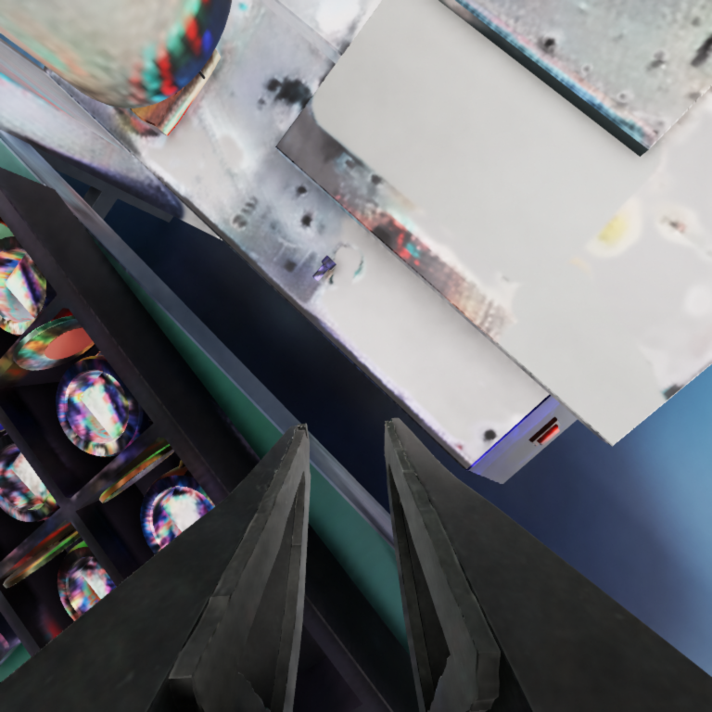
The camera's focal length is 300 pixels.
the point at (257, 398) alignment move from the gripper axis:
left 4.4 cm, then down 2.3 cm
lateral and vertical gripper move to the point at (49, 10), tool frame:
left 5.7 cm, then up 10.1 cm
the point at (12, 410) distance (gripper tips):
16.1 cm
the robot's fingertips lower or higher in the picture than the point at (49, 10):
lower
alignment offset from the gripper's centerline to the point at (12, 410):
left 15.4 cm, then down 2.0 cm
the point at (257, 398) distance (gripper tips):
7.0 cm
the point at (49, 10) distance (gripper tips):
11.7 cm
